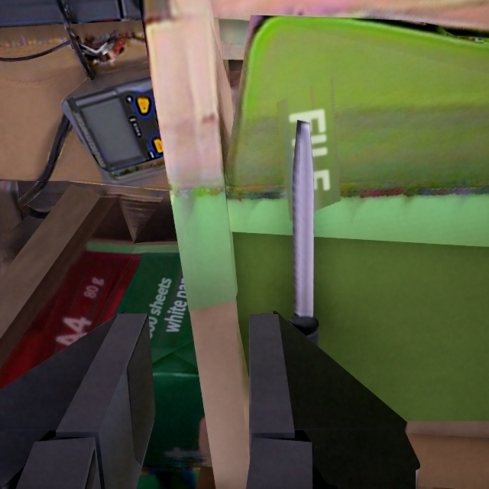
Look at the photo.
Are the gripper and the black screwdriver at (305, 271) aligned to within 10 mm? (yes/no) no
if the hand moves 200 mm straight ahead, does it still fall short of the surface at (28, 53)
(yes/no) yes
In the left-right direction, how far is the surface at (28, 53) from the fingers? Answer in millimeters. left 157 mm
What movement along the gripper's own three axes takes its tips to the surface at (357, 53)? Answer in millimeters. right 40 mm, up 66 mm, forward 47 mm
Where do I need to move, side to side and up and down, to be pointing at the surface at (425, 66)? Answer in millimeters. right 58 mm, up 63 mm
